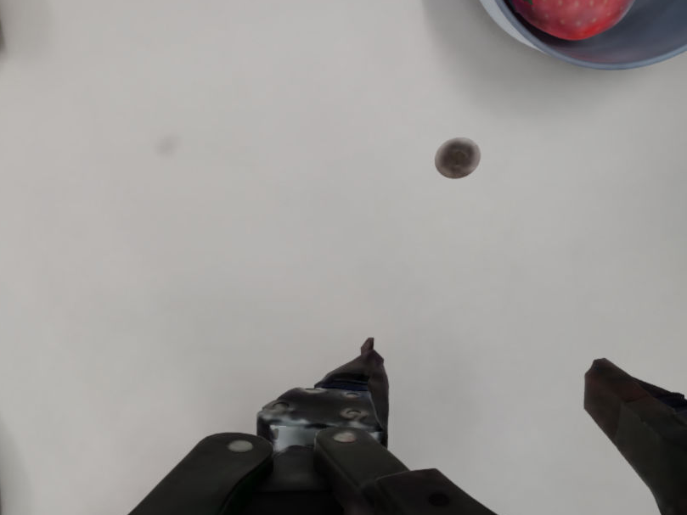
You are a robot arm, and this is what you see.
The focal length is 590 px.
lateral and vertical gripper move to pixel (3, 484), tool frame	26.0cm left and 12.5cm down
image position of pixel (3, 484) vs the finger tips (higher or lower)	lower
